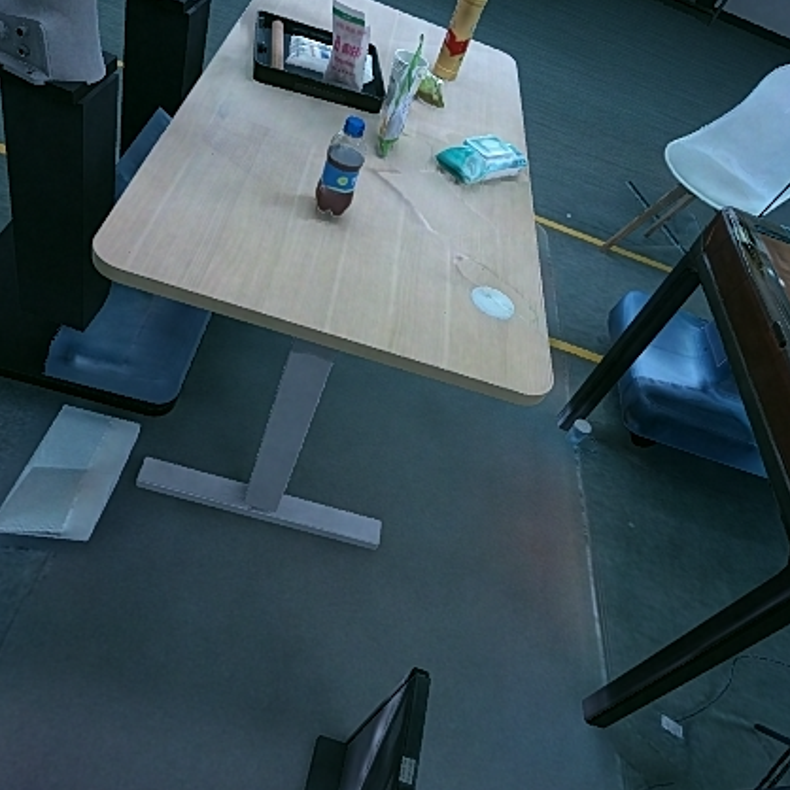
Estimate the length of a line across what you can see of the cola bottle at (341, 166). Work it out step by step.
True size ≈ 12.5 cm
Endpoints: (328, 211), (351, 136)
Apparent size = √((351 - 328)² + (211 - 136)²) = 78 px
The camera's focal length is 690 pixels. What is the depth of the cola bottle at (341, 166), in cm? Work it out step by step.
Depth = focal length · true size / apparent size = 690 · 12.5 / 78 = 110.6 cm
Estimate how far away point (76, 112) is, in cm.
114.9
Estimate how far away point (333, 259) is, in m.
1.076
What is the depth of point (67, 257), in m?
1.373
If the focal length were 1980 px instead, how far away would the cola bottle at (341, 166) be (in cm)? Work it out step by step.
Depth = focal length · true size / apparent size = 1980 · 12.5 / 78 = 317.3 cm
